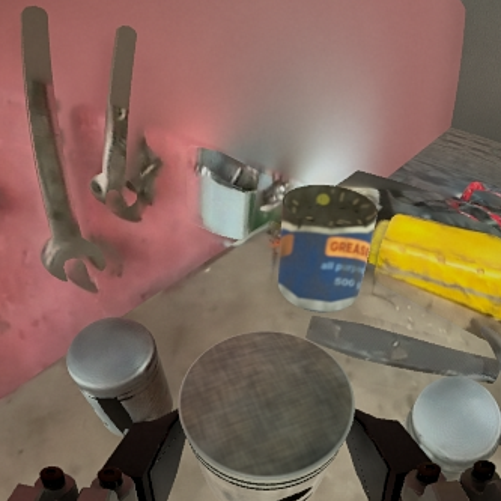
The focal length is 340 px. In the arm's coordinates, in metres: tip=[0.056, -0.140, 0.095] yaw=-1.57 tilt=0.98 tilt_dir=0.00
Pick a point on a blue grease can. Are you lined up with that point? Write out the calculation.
Blue grease can: pixel (322, 276)
Where the gripper would land if it went straight down: (260, 481)
Offset right in the picture: about 0.053 m
Offset up in the picture: about 0.158 m
Picture right, in the arm's axes = (cos(yaw), sin(yaw)) = (cos(-1.57), sin(-1.57)) = (0.001, -1.000)
Picture up, in the arm's axes = (-sin(yaw), cos(yaw)) = (1.000, 0.001)
Move = offset right * picture right + offset up * picture up = 0.053 * (0.001, -1.000) + 0.158 * (1.000, 0.001) = (0.158, -0.053) m
Goal = tip + move = (0.056, -0.140) + (0.158, -0.053) = (0.214, -0.193) m
Length of the move = sqrt(0.158^2 + (-0.053)^2) = 0.167 m
Lined up (within 0.02 m)? 0.167 >= 0.02, so no
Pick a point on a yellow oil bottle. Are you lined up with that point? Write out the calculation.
Yellow oil bottle: pixel (422, 271)
Where the gripper would land if it went straight down: (260, 481)
Offset right in the picture: about 0.164 m
Offset up in the picture: about 0.183 m
Picture right, in the arm's axes = (cos(yaw), sin(yaw)) = (cos(-1.57), sin(-1.57)) = (0.001, -1.000)
Picture up, in the arm's axes = (-sin(yaw), cos(yaw)) = (1.000, 0.001)
Move = offset right * picture right + offset up * picture up = 0.164 * (0.001, -1.000) + 0.183 * (1.000, 0.001) = (0.183, -0.164) m
Goal = tip + move = (0.056, -0.140) + (0.183, -0.164) = (0.239, -0.304) m
Length of the move = sqrt(0.183^2 + (-0.164)^2) = 0.246 m
Lined up (within 0.02 m)? 0.246 >= 0.02, so no
